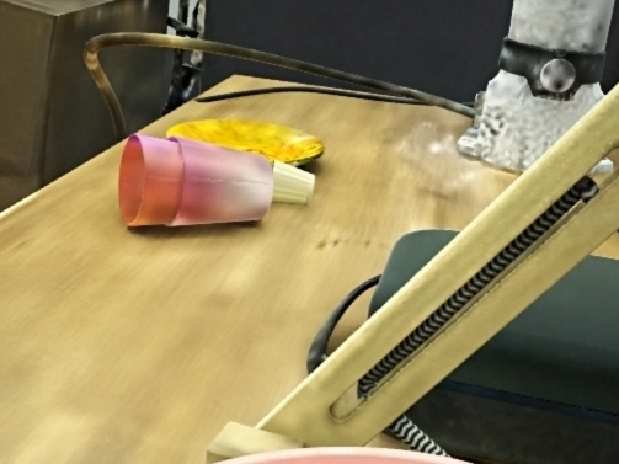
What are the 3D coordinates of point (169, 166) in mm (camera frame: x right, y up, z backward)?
(-111, 52, -702)

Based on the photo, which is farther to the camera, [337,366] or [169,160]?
[169,160]

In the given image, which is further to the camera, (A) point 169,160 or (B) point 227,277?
(A) point 169,160

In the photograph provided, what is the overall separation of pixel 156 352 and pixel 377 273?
8.50 inches

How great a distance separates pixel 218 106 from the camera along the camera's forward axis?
3.921ft

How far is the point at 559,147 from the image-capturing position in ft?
0.826

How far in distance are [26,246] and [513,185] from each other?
1.624 ft

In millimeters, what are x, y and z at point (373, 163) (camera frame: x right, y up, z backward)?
(73, 78, -1002)

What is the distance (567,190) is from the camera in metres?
0.255

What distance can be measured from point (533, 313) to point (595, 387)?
53mm

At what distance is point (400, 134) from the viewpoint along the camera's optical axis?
114.7 cm

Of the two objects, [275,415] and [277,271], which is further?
[277,271]

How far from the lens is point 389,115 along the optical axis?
125.5cm

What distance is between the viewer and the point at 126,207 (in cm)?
75.0

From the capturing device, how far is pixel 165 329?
0.568 meters

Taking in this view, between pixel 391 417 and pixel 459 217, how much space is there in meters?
0.569

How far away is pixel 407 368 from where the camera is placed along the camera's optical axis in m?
0.289

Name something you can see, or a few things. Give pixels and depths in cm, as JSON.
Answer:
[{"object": "desk lamp", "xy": [439, 318], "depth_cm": 28.2}]
